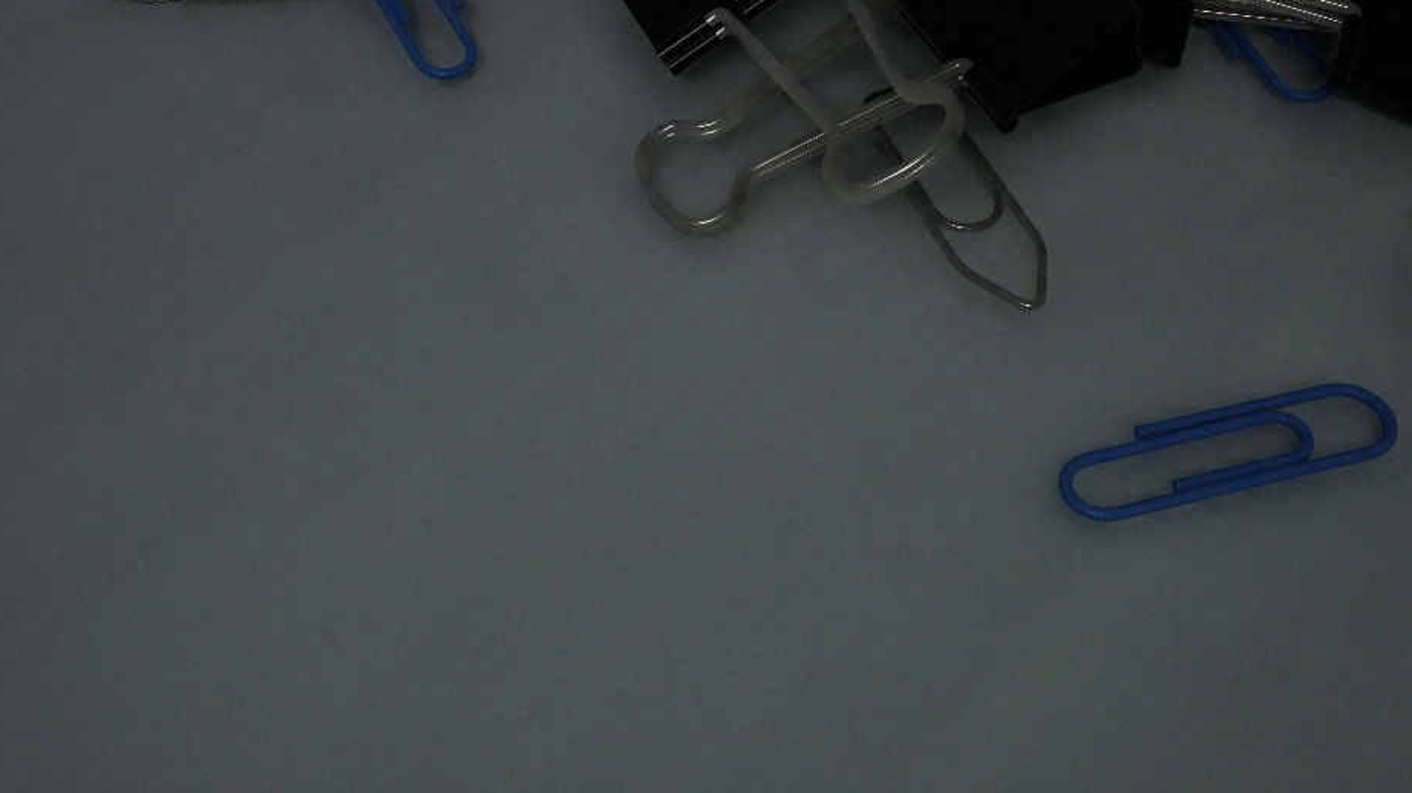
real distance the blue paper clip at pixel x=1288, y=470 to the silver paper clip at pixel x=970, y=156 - 4.1 cm
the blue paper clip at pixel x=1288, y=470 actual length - 2.8 cm
